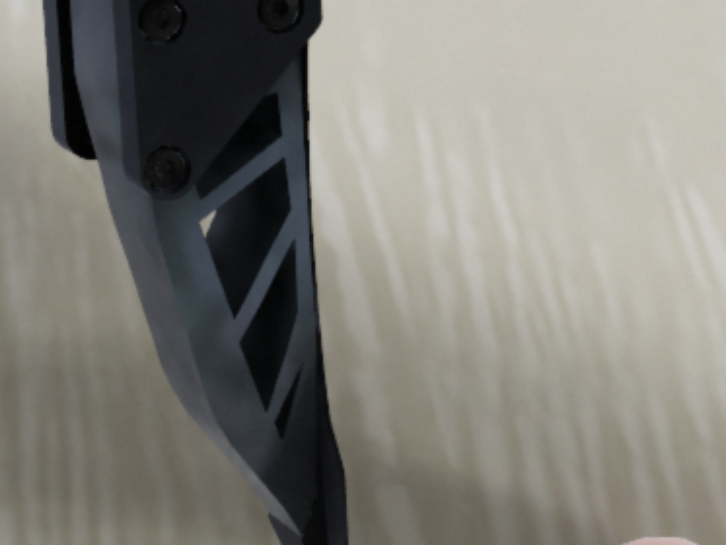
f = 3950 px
> How far back from the lens is pixel (x=113, y=156) (millimeters)?
Close to 500 millimeters.
> How far back from the lens is pixel (x=185, y=69) (millimeters)?
Close to 479 millimeters.
> How far back from the lens is pixel (x=302, y=396) (millimeters)?
Close to 502 millimeters.
> How far back from the lens is pixel (x=647, y=289) (millimeters)?
Close to 625 millimeters.
> How far back from the lens is pixel (x=505, y=2) (millimeters)?
Close to 707 millimeters.
> How far back from the lens is pixel (x=507, y=82) (millimeters)?
Close to 681 millimeters.
> How far off is pixel (x=141, y=320) from whoever took this picture (millimeters)?
The depth is 609 millimeters.
> Could you tell me how far apart pixel (x=505, y=2) and pixel (x=507, y=82) really are (millimeters)?
The distance is about 30 millimeters.
